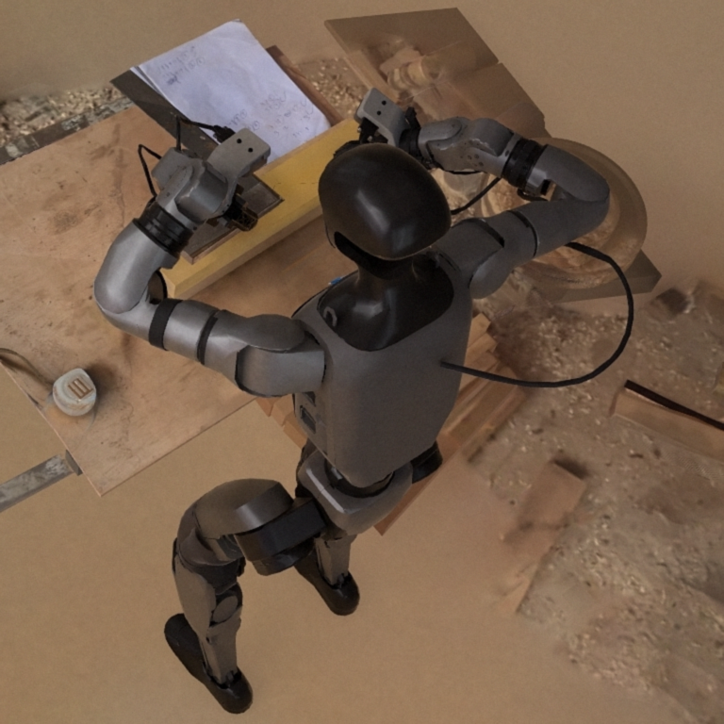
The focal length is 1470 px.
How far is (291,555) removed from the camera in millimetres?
1940

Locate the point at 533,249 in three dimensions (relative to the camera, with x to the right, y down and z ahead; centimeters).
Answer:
(20.4, -13.5, 175.7)

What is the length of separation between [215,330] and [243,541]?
0.429 meters

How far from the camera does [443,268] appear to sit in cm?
168.2

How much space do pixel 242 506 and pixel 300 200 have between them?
16.25 inches

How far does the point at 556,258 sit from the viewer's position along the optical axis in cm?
282.6

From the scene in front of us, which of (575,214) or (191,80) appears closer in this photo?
(575,214)

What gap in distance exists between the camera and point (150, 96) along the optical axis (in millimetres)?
1964

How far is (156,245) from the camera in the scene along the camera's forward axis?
163.9cm

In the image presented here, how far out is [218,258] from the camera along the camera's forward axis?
74.13 inches

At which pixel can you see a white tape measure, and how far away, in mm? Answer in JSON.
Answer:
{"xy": [70, 401], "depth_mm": 1780}

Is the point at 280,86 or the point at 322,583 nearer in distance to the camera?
the point at 280,86

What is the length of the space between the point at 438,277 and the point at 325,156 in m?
0.406

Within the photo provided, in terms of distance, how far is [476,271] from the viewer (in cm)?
170.8

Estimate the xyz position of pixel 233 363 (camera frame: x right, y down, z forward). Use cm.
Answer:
(-14.1, 0.2, 161.6)

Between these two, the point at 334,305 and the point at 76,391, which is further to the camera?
the point at 76,391

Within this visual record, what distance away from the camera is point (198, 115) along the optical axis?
80.96 inches

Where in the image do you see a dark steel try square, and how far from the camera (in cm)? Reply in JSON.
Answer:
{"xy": [123, 83], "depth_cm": 197.0}

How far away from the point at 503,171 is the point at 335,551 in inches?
34.61
